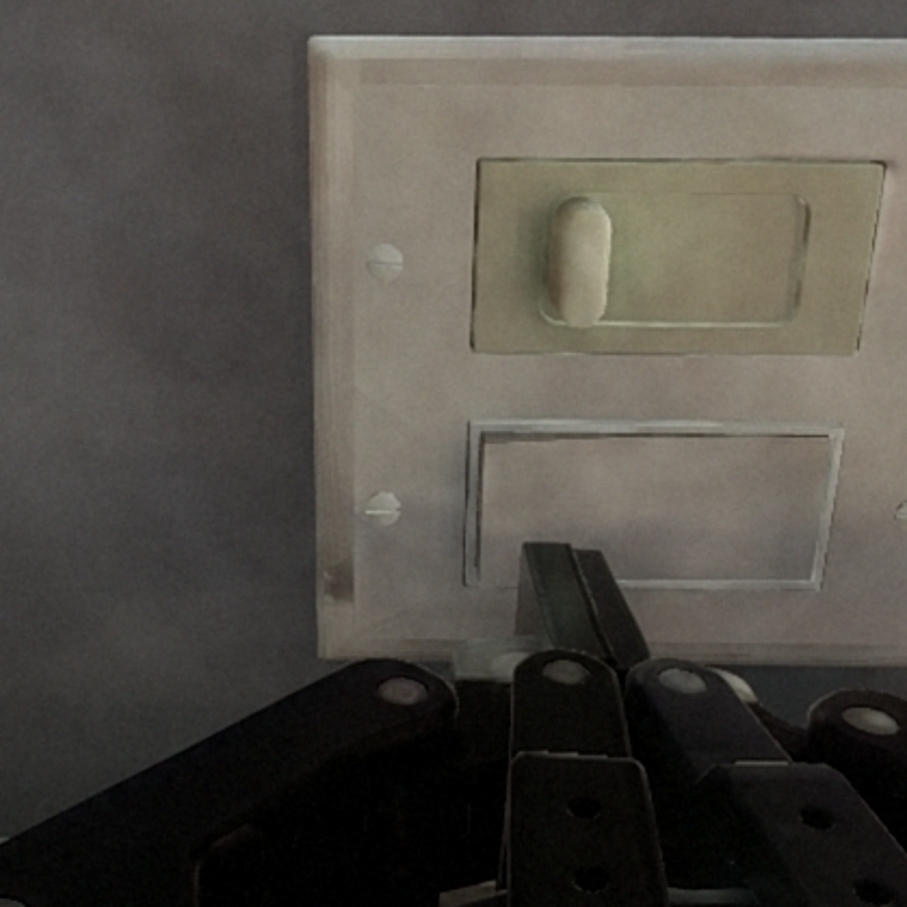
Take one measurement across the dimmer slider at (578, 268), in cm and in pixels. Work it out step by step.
Physical size ≈ 2.1 cm
Opposite edges: (575, 326), (582, 196)
Size in the image = √((582 - 575)² + (326 - 196)²) = 130 px
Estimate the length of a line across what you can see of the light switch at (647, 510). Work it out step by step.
Physical size ≈ 6.3 cm
Opposite edges: (478, 509), (820, 513)
Size in the image = √((820 - 478)² + (513 - 509)²) = 342 px
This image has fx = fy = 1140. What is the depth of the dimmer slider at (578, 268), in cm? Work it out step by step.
Distance = focal length × physical size / size in the image = 1140 × 2.1 / 130 = 18.4 cm
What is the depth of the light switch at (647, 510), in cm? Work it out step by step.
Distance = focal length × physical size / size in the image = 1140 × 6.3 / 342 = 21.0 cm
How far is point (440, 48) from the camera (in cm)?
18.3
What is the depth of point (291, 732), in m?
0.11
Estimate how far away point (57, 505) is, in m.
0.22
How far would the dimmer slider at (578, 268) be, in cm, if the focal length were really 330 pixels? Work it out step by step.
Distance = focal length × physical size / size in the image = 330 × 2.1 / 130 = 5.3 cm
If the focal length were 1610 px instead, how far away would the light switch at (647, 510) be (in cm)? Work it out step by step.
Distance = focal length × physical size / size in the image = 1610 × 6.3 / 342 = 29.7 cm
